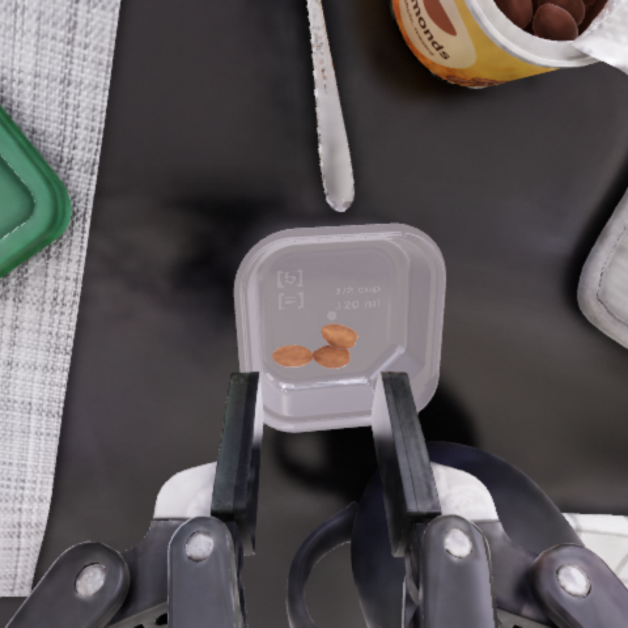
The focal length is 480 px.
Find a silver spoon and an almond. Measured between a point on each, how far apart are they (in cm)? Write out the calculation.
Silver spoon: at (338, 185), depth ≈ 21.3 cm
Almond: at (339, 357), depth ≈ 23.5 cm
Gap in the image plane ≈ 7.9 cm
Depth gap = 23.5 - 21.3 = 2.2 cm
Distance = √(gap in the image plane² + depth gap²) = √(7.9² + 2.2²) = 8.2 cm
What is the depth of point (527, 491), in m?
0.21
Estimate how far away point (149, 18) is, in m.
0.19
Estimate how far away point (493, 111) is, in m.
0.21
